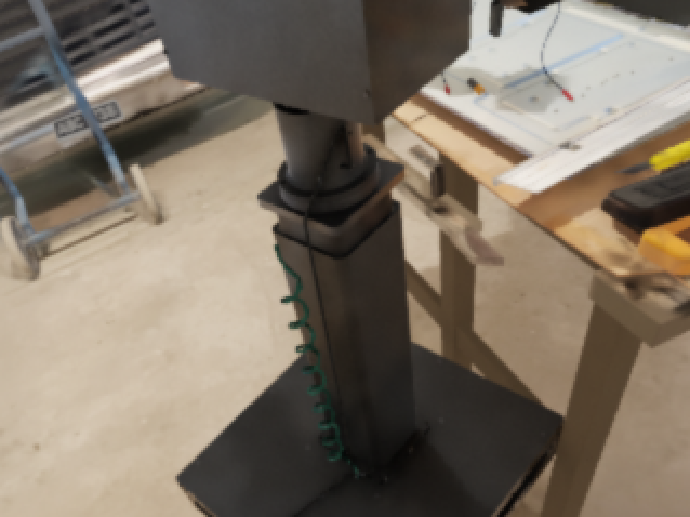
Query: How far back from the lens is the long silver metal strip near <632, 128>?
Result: about 1.018 m
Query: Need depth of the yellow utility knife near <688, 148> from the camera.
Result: about 1.020 m
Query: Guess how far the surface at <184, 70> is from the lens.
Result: about 0.747 m
